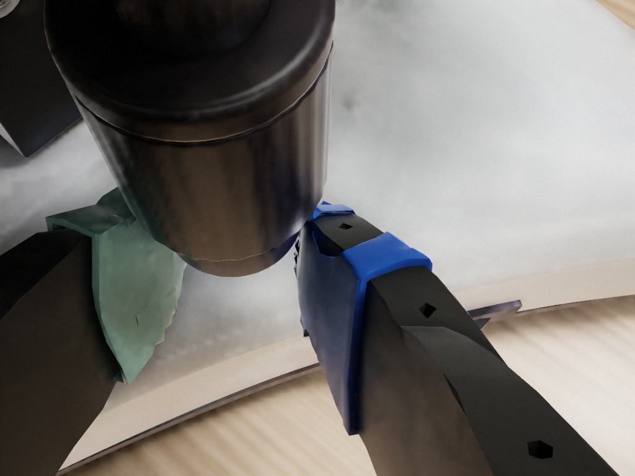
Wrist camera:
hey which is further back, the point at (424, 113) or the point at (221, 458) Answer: point at (221, 458)
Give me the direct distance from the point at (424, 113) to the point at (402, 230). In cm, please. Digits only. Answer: 2.6
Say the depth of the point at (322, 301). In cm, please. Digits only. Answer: 10.1
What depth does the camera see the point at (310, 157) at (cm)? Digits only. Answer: 7.9
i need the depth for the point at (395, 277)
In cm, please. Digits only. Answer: 8.7
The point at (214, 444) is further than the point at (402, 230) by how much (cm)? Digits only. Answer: 3.1
